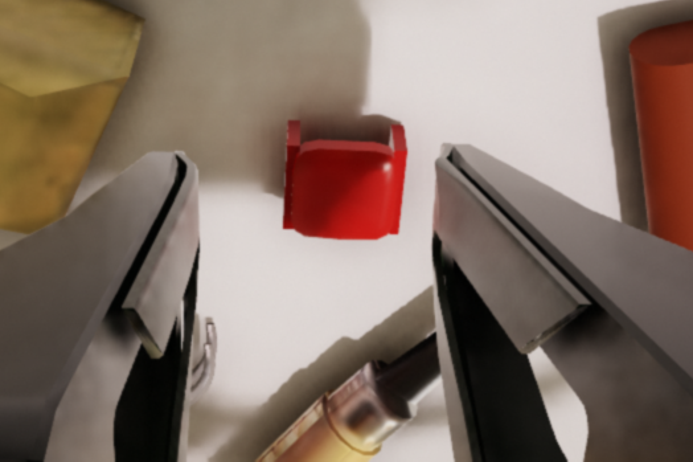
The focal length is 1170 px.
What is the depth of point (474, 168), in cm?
12.5
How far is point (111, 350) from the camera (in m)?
0.09
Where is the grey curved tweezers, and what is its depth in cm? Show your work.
Pixel: (200, 372)
Edge pixels: (198, 399), (211, 323)
Size in the image = sqrt((211 - 198)^2 + (399 - 323)^2) = 77 px
Real size ≈ 1.2 cm
Distance from the camera = focal length * real size / size in the image = 1170 * 1.2 / 77 = 18.2 cm
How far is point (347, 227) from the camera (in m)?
0.17
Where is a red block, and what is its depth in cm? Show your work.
Pixel: (351, 195)
Edge pixels: (284, 178), (404, 183)
Size in the image = sqrt((404 - 284)^2 + (183 - 178)^2) = 120 px
Real size ≈ 1.7 cm
Distance from the camera = focal length * real size / size in the image = 1170 * 1.7 / 120 = 16.6 cm
